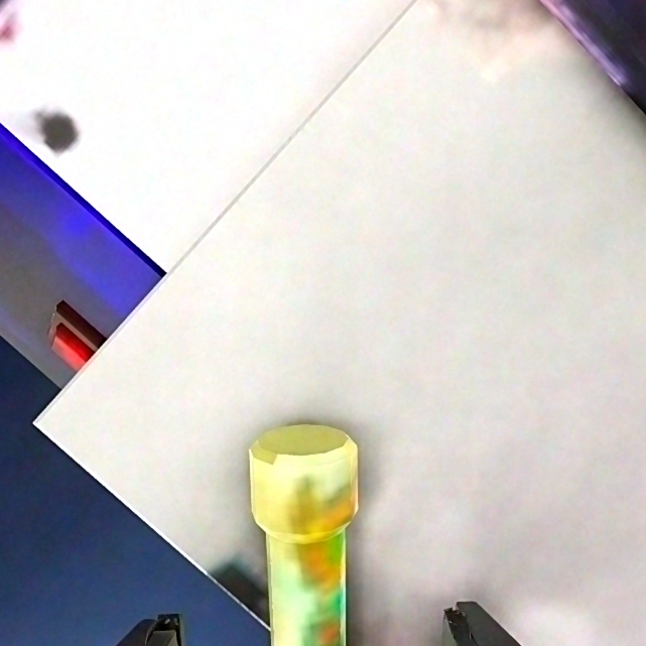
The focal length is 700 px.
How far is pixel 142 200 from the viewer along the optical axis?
5.13 inches

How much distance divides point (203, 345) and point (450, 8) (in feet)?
0.18

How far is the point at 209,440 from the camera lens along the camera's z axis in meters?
0.09

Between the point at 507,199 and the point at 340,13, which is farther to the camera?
the point at 340,13

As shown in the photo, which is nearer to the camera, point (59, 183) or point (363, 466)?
point (363, 466)

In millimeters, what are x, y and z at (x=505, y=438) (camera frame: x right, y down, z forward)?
(24, 15, 93)

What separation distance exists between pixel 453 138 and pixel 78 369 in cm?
11.2

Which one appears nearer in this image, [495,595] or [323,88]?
[495,595]

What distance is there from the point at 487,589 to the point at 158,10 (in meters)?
0.11

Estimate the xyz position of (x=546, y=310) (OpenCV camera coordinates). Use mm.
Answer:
(29, -2, 91)

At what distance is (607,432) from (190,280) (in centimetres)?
5.8

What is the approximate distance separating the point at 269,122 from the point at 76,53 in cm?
3.8

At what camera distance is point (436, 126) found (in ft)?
0.29

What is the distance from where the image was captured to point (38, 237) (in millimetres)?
148

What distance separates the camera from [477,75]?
0.09m

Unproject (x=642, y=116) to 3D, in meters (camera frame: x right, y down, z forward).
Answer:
(0.041, -0.027, 0.088)

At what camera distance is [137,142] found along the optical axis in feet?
0.42

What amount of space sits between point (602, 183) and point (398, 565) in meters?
0.06

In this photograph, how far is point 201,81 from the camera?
128 mm

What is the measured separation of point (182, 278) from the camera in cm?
9.1

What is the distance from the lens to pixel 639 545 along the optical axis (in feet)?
0.31
